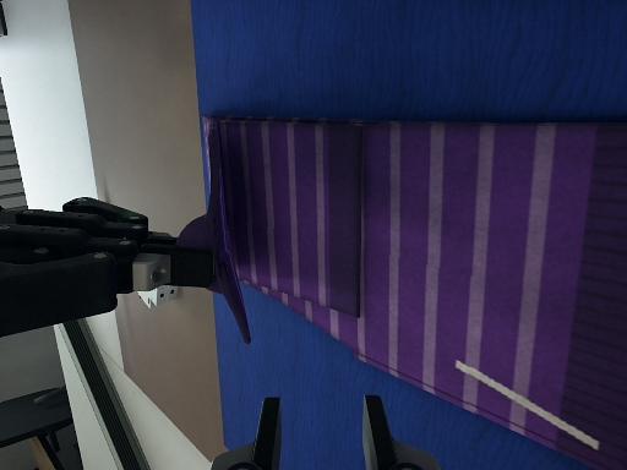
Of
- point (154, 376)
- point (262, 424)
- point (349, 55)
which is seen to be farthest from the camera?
point (154, 376)

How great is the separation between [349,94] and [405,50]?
0.045 meters

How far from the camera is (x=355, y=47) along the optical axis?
10.38 inches

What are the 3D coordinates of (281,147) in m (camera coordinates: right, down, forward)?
(-0.022, -0.060, 0.311)

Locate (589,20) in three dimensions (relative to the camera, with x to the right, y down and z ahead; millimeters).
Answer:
(111, -87, 182)

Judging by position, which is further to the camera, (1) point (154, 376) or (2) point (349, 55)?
(1) point (154, 376)

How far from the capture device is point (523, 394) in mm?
232

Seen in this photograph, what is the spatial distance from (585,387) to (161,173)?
617mm

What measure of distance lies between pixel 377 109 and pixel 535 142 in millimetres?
94

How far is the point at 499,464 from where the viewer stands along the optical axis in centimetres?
26.3

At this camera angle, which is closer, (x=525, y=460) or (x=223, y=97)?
(x=525, y=460)

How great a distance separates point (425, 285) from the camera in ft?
0.848

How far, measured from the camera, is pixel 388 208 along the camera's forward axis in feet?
0.865

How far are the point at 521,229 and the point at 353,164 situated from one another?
102 mm

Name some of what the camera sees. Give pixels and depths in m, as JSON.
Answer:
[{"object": "purple striped cloth", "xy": [507, 218], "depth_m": 0.216}]

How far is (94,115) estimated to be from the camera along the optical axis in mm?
809

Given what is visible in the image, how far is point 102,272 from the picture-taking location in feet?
0.680

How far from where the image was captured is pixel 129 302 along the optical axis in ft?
3.001
